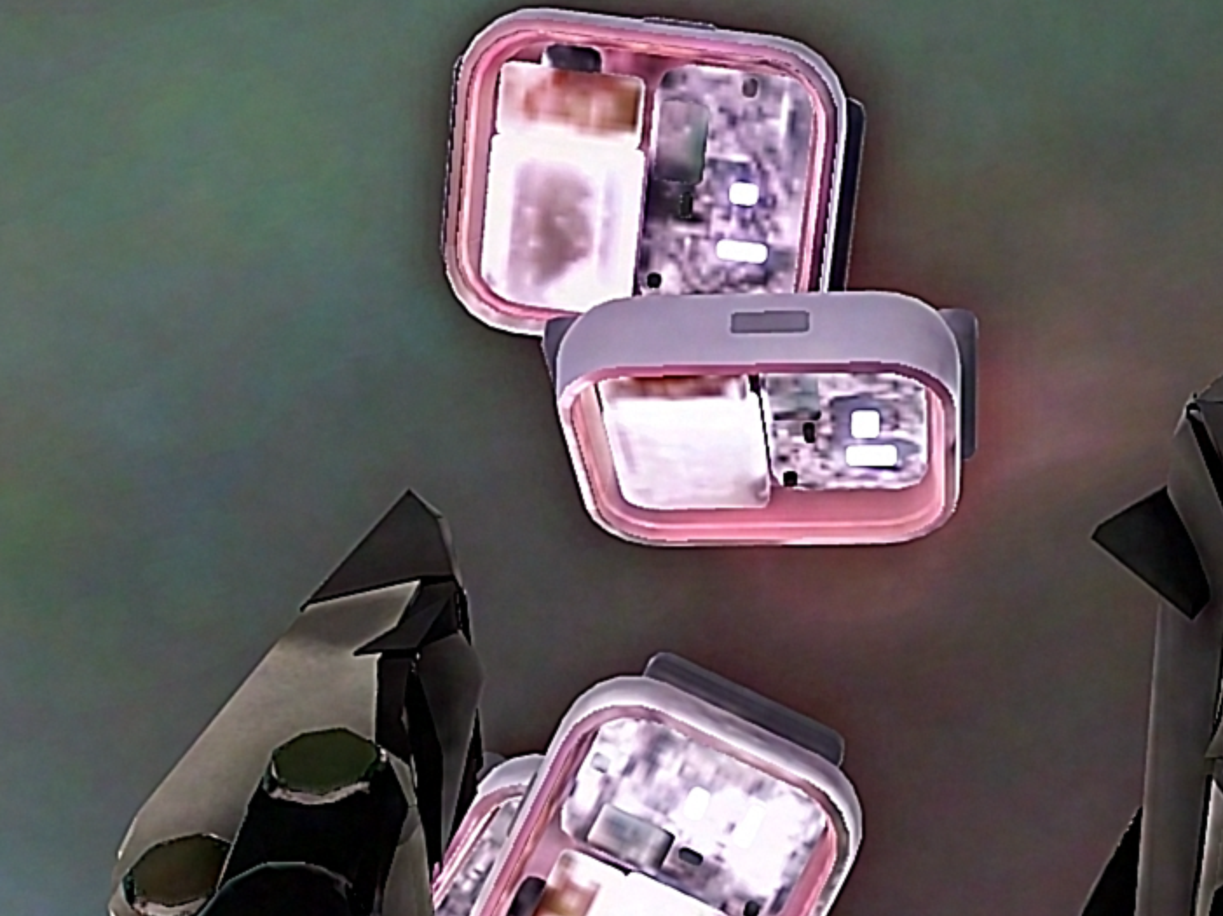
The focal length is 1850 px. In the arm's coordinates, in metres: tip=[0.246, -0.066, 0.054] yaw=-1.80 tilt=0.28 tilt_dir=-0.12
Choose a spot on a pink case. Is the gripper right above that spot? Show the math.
Pink case: pixel (763, 419)
Where the gripper would land: (833, 465)
Gap right in the image ~ -0.009 m
Gap up in the image ~ 0.006 m
Image right, in the arm's axes = (cos(yaw), sin(yaw)) = (cos(-1.80), sin(-1.80)) = (-0.227, -0.974)
Image up, in the arm's axes = (-sin(yaw), cos(yaw)) = (0.974, -0.227)
Move = gap right * image right + gap up * image up = -0.009 * (-0.227, -0.974) + 0.006 * (0.974, -0.227) = (0.008, 0.007) m
Goal = tip + move = (0.246, -0.066) + (0.008, 0.007) = (0.254, -0.059) m
Length of the move = sqrt(0.008**2 + 0.007**2) = 0.011 m
Lined up (within 0.02 m)? 0.011 < 0.02, so yes
